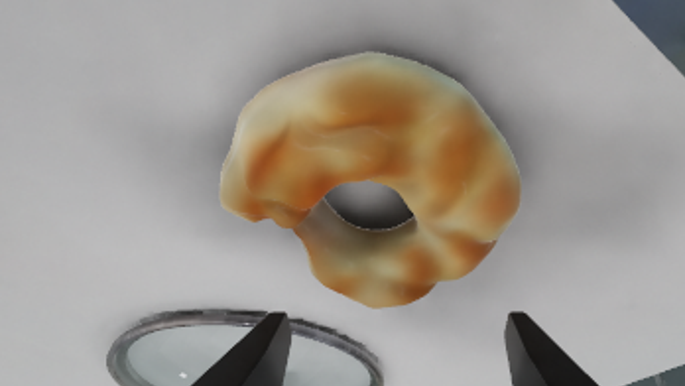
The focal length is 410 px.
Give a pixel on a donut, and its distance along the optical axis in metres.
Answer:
(445,180), 0.120 metres

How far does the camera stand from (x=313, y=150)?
0.118 metres

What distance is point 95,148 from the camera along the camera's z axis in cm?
16.1

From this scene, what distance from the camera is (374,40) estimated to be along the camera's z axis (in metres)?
0.118

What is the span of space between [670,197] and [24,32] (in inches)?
8.73

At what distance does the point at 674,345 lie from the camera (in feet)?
0.727

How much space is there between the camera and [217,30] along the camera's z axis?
0.123 meters

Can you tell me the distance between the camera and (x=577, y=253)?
172 millimetres

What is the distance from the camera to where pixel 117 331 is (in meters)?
0.261

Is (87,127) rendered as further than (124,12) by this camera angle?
Yes

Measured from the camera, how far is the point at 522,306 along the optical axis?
0.677 feet

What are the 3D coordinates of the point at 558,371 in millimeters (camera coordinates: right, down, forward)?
(44, 36, 76)

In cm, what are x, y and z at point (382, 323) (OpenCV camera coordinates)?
(2.6, 7.4, 23.1)

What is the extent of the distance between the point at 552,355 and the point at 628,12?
0.964m

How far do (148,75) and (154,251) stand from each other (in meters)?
0.092

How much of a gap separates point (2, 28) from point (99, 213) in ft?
0.251
